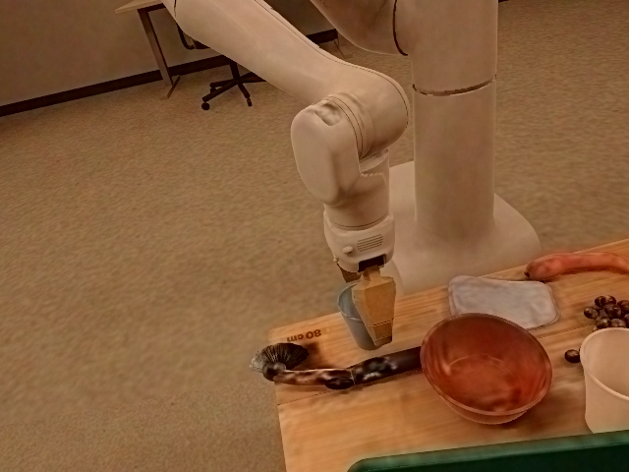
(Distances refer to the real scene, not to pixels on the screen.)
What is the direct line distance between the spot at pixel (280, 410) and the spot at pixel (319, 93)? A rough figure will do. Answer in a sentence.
Taking depth into account, the spot at pixel (280, 410) and the spot at pixel (319, 93) are 42 centimeters apart.
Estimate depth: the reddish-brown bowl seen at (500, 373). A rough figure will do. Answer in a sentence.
From the viewpoint of this photo, the reddish-brown bowl seen at (500, 373) is 58 centimeters away.
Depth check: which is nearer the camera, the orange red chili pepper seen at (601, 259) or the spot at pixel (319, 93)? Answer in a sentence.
When the orange red chili pepper seen at (601, 259) and the spot at pixel (319, 93) are compared by distance to the camera, the closer is the spot at pixel (319, 93).
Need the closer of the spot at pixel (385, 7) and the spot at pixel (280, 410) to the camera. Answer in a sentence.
Looking at the spot at pixel (385, 7) and the spot at pixel (280, 410), the camera sits closer to the spot at pixel (280, 410).
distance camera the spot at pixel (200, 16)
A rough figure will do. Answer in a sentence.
The spot at pixel (200, 16) appears at a camera distance of 52 centimeters.
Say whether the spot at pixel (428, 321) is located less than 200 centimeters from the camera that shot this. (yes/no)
yes
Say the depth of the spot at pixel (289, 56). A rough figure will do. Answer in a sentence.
Measured from the camera, the spot at pixel (289, 56) is 49 centimeters away.
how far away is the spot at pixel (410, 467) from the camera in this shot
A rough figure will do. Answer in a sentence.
The distance between the lens and the spot at pixel (410, 467) is 44 centimeters.
